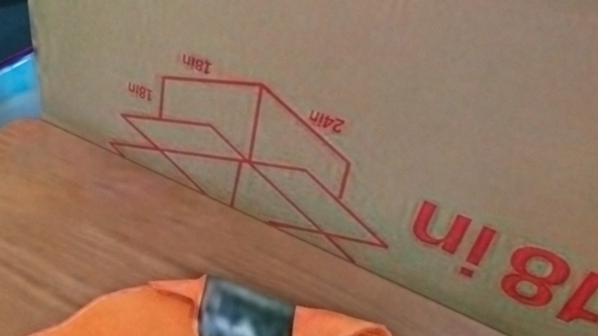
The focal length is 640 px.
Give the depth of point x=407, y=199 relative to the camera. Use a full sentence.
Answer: The depth of point x=407, y=199 is 11.2 in.
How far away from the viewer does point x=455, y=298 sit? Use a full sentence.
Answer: From where the picture was taken, point x=455, y=298 is about 11.9 in away.
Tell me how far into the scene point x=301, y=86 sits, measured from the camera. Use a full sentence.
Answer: The camera is separated from point x=301, y=86 by 10.8 in.
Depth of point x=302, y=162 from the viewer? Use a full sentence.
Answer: The image puts point x=302, y=162 at a depth of 11.7 in.
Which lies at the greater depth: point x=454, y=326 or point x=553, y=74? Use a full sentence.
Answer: Of point x=454, y=326 and point x=553, y=74, the camera is farther from point x=454, y=326.
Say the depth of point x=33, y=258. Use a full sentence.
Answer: The range from the camera to point x=33, y=258 is 11.4 in.
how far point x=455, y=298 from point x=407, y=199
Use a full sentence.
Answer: The direct distance between point x=455, y=298 and point x=407, y=199 works out to 2.2 in.
